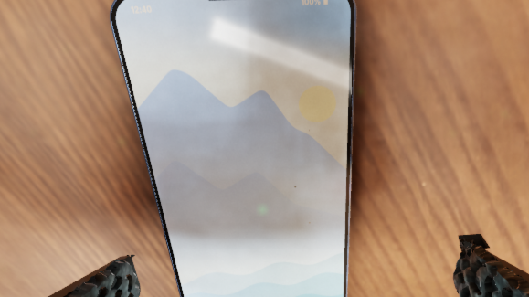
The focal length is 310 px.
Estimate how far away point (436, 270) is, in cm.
15.3
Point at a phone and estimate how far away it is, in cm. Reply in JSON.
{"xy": [280, 73], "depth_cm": 10.3}
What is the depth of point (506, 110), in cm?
12.3
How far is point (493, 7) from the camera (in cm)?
10.8
